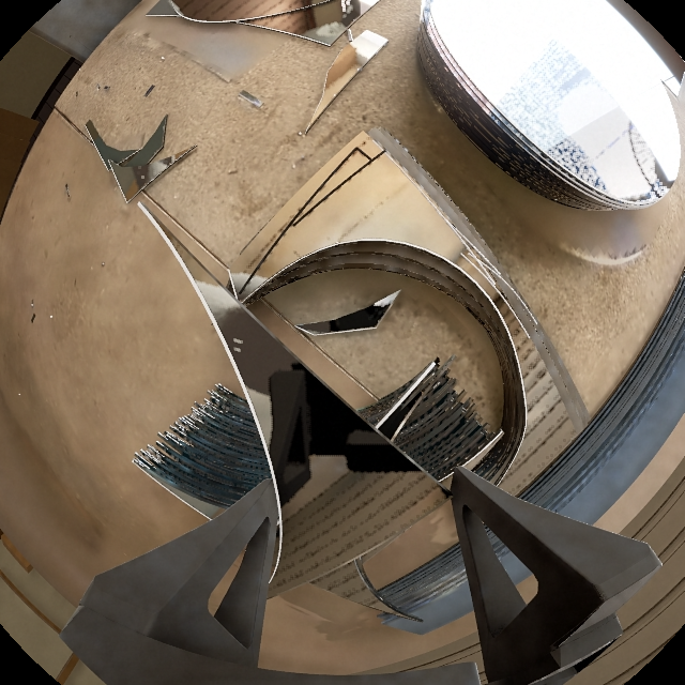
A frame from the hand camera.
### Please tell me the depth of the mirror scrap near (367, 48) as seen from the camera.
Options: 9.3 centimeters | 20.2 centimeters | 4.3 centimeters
20.2 centimeters

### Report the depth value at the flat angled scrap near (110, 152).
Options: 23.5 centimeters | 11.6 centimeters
23.5 centimeters

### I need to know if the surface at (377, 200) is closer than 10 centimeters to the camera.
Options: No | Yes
No

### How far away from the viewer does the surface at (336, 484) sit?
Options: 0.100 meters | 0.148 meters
0.100 meters

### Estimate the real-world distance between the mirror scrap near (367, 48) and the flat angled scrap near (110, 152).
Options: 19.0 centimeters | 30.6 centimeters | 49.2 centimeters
30.6 centimeters

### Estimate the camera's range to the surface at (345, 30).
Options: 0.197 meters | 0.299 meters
0.197 meters

